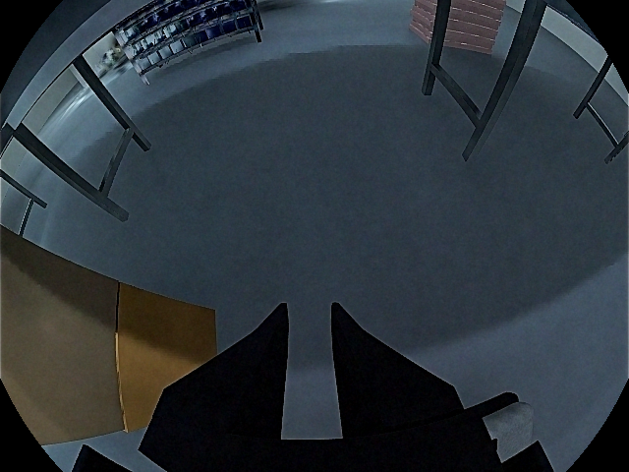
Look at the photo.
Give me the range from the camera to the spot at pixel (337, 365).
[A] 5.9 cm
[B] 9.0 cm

[B]

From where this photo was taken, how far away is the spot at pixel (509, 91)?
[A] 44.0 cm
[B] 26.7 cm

[A]

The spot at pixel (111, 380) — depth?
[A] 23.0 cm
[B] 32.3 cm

[A]

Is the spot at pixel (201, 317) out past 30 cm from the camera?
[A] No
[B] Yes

[B]

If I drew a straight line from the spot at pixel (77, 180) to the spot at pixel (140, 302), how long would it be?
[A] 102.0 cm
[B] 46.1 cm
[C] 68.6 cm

[C]

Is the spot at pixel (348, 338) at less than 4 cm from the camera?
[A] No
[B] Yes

[A]

